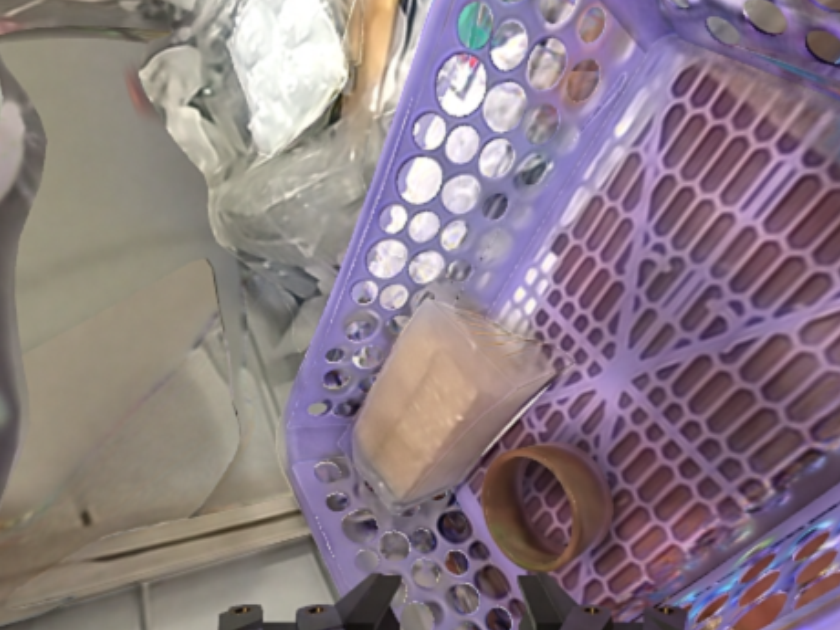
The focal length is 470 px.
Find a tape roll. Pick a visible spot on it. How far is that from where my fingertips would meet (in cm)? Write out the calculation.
Where the fingertips would meet: at (459, 603), depth ≈ 18.6 cm
Tape roll: at (504, 477), depth ≈ 36.5 cm
Ahead = object depth − fingertip depth = 36.5 − 18.6 = 17.9 cm
Right of the fingertips ≈ 3.1 cm
Down from the fingertips ≈ -1.4 cm
Total distance = √(ahead² + right² + down²) = √(17.9² + 3.1² + (-1.4)²) = 18.2 cm
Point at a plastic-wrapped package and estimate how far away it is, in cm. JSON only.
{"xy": [462, 360], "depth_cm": 33.8}
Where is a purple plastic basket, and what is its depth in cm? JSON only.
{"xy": [714, 411], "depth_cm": 28.4}
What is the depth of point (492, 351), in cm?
33.5
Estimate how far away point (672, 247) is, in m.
0.297
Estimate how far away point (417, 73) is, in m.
0.267
